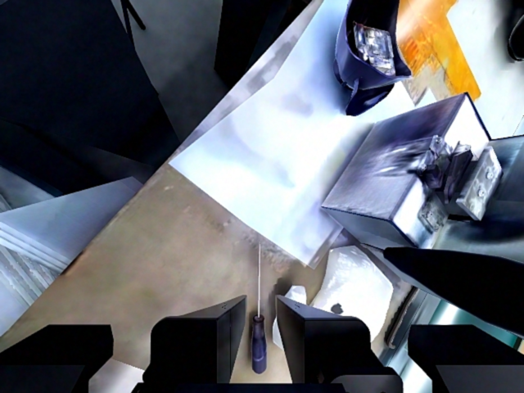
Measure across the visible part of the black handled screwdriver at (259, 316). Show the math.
Real size ≈ 13.2 cm
Endpoints: (259, 240), (259, 374)
Size in the image = 374 - 240 = 134 px
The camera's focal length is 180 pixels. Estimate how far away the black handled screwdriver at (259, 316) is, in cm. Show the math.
Depth = focal length × real size / size in the image = 180 × 13.2 / 134 = 17.7 cm
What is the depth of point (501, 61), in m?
0.306
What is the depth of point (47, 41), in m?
0.144
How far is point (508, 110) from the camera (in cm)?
32.6
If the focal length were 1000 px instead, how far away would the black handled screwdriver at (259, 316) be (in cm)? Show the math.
Depth = focal length × real size / size in the image = 1000 × 13.2 / 134 = 98.5 cm
